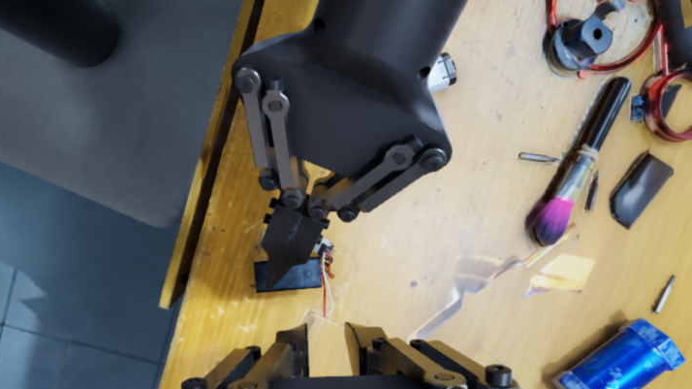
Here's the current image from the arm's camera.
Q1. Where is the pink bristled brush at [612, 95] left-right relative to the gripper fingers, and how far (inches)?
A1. Estimate: 7.1 in to the right.

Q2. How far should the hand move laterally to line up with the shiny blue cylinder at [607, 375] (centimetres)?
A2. It comes to 17.8 cm to the right.

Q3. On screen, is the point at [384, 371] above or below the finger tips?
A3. In the frame, the point at [384, 371] is below the finger tips.

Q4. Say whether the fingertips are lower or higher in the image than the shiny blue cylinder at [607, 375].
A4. The fingertips are higher in the image.

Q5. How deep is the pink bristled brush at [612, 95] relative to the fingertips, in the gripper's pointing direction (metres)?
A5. Approximately 0.051 m.

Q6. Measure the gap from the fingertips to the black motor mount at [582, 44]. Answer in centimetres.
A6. About 22.0 cm.

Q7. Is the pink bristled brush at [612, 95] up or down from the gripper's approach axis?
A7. It's up.

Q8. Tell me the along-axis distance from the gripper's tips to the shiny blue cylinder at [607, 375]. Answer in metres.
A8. Close to 0.041 m.

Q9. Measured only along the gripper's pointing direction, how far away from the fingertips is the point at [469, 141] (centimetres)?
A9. Looks like 6.1 cm.

